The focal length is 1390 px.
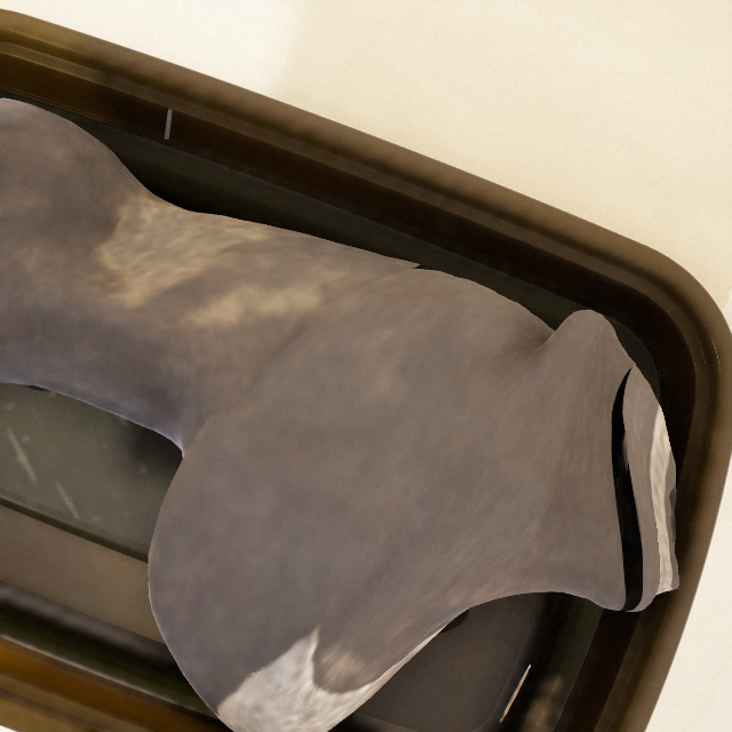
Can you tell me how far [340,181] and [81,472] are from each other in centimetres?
9.7

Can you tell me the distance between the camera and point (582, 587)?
0.912 ft

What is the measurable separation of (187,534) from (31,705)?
0.172ft

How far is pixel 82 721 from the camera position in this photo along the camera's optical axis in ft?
0.985

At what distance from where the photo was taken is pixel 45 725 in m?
0.296

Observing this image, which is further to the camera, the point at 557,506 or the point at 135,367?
the point at 135,367

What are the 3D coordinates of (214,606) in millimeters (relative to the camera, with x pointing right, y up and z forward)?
(-31, -50, 287)

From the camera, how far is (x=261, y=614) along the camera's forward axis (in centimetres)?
28.1

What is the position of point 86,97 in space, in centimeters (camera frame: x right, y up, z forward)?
(-6.6, 6.3, 33.0)

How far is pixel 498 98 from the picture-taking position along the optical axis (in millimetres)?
370

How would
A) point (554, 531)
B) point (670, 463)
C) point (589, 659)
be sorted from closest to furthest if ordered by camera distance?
point (554, 531) < point (670, 463) < point (589, 659)

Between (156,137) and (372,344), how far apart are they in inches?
3.41

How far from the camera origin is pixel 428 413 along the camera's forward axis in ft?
0.890

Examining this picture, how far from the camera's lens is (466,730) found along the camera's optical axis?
34.2cm

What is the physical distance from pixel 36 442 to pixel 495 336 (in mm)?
126

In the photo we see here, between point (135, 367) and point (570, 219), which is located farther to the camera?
point (570, 219)

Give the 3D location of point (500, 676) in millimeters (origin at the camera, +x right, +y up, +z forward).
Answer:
(33, -77, 345)

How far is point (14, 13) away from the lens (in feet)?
1.060

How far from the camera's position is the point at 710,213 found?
0.368 m

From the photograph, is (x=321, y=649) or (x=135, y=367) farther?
(x=135, y=367)

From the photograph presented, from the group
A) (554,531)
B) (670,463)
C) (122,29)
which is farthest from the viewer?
(122,29)

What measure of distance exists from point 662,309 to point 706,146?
0.068m

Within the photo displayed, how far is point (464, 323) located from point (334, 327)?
0.090ft
